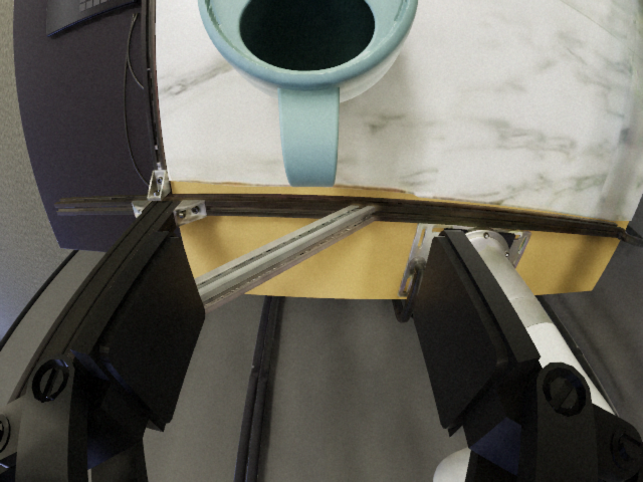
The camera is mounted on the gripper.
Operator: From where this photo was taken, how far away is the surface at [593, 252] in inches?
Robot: 14.7in
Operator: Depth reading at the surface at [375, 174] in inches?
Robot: 12.1in
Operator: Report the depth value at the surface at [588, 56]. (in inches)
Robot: 8.0in
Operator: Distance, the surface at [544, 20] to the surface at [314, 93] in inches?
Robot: 12.6in
